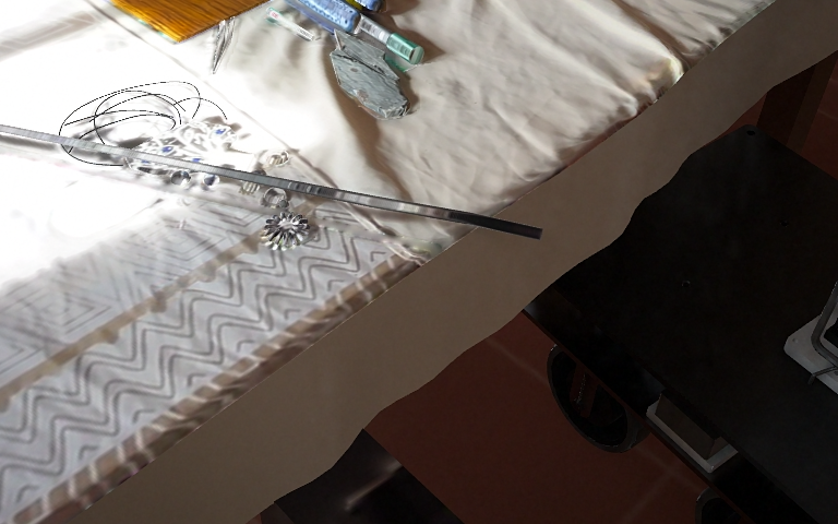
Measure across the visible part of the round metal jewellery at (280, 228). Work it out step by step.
Real size ≈ 3.4 cm
Opposite edges: (263, 228), (309, 228)
Apparent size = 309 - 263 = 46 px
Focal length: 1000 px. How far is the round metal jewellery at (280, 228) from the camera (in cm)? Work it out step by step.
Depth = focal length × real size / apparent size = 1000 × 3.4 / 46 = 73.9 cm
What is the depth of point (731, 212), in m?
1.377
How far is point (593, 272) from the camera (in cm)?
128.8
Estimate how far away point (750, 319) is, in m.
1.240
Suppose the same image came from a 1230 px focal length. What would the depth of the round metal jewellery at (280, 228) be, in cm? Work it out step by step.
Depth = focal length × real size / apparent size = 1230 × 3.4 / 46 = 90.9 cm
